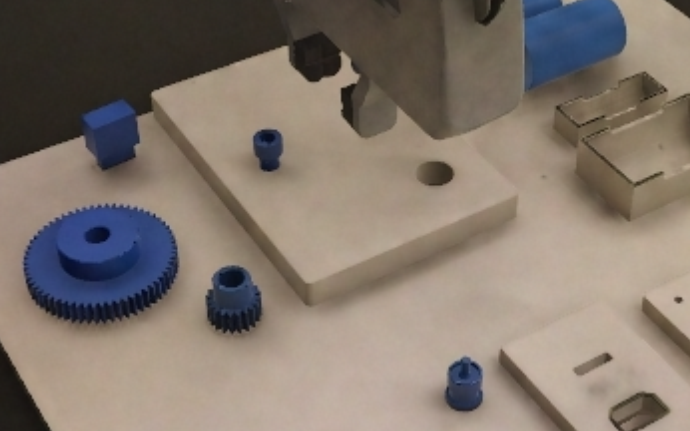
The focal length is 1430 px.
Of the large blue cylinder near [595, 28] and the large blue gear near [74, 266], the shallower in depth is the large blue gear.
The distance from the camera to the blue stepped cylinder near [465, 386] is 535 mm.
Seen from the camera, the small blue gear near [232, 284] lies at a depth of 581 mm.
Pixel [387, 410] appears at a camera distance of 546 mm.
